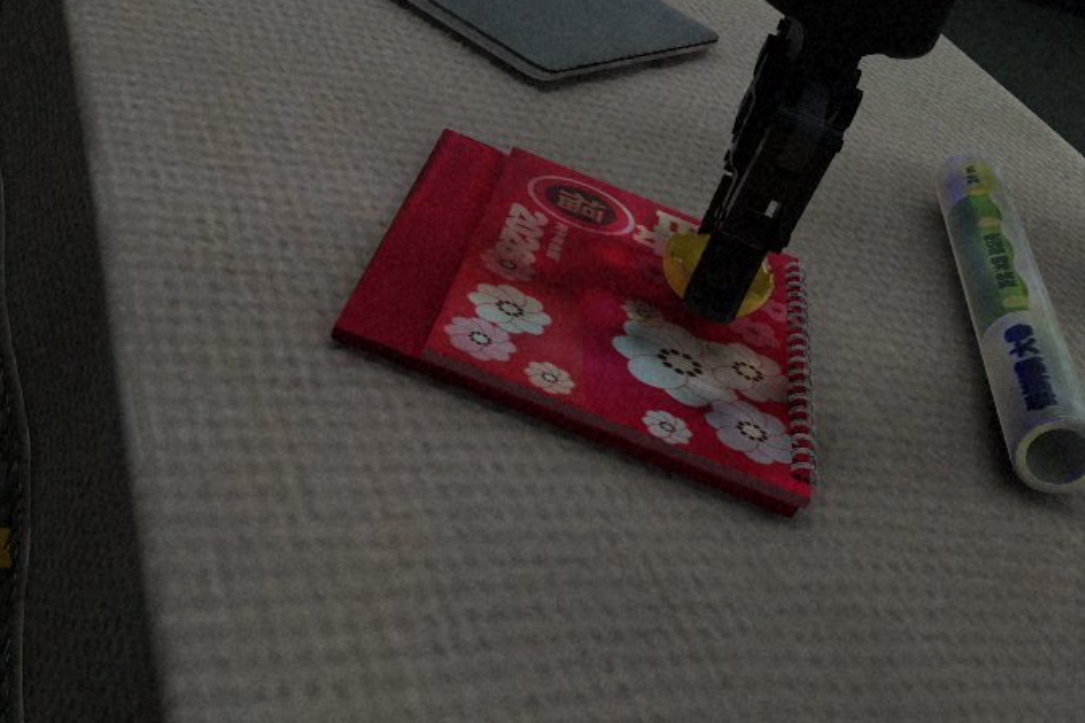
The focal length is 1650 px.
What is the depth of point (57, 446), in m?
0.601
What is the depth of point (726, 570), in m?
0.563
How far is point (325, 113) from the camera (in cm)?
77.2
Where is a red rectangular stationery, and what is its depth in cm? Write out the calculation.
Position in the image: (528, 308)
Opposite edges: (388, 228), (814, 396)
Size in pixels = √((814 - 388)² + (396 - 228)²) = 458 px
Actual size ≈ 18.6 cm
Distance from the camera = focal length · actual size / size in pixels = 1650 · 18.6 / 458 = 67.0 cm
